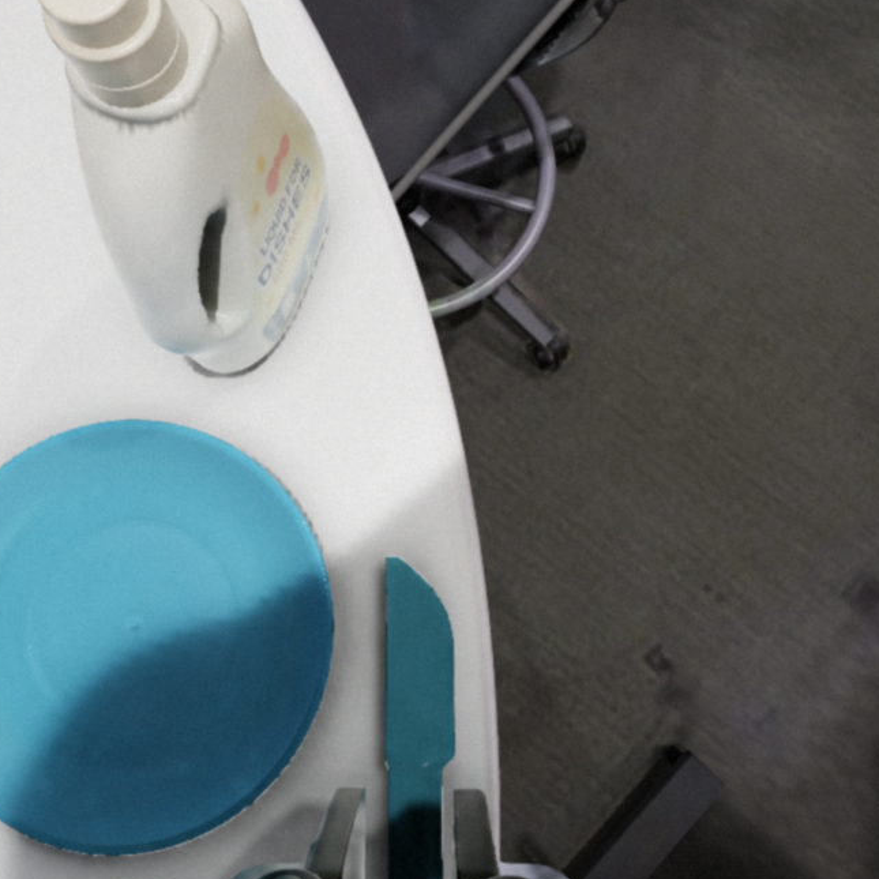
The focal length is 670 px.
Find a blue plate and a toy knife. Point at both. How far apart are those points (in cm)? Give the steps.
Blue plate: at (98, 558), depth ≈ 16.5 cm
Toy knife: at (420, 795), depth ≈ 15.8 cm
Gap across the image ≈ 9.7 cm
Depth gap = 16.5 − 15.8 = 0.7 cm
Total distance = √(gap across the image² + depth gap²) = √(9.7² + 0.7²) = 9.7 cm
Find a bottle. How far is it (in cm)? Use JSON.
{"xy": [176, 49], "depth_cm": 9.6}
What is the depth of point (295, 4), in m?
0.19
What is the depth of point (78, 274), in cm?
17.9
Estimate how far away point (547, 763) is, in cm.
115.2
